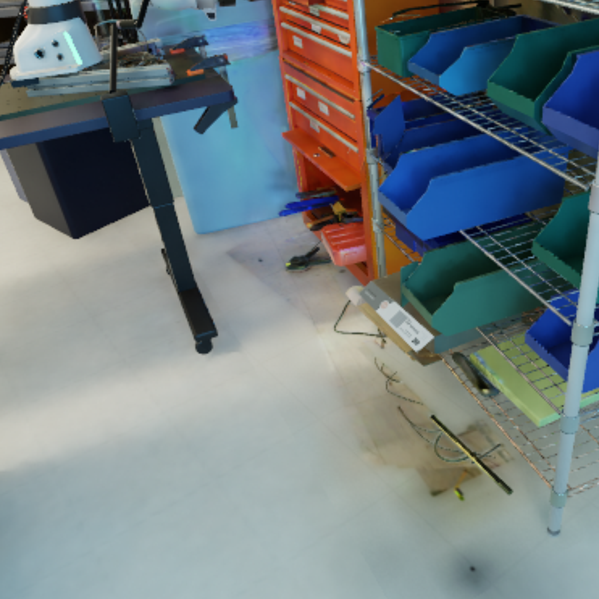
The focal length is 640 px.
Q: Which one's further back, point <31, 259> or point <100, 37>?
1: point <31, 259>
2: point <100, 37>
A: 2: point <100, 37>
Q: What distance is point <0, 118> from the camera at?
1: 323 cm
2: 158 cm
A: 2: 158 cm
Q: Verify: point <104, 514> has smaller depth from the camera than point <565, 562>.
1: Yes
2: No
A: 2: No
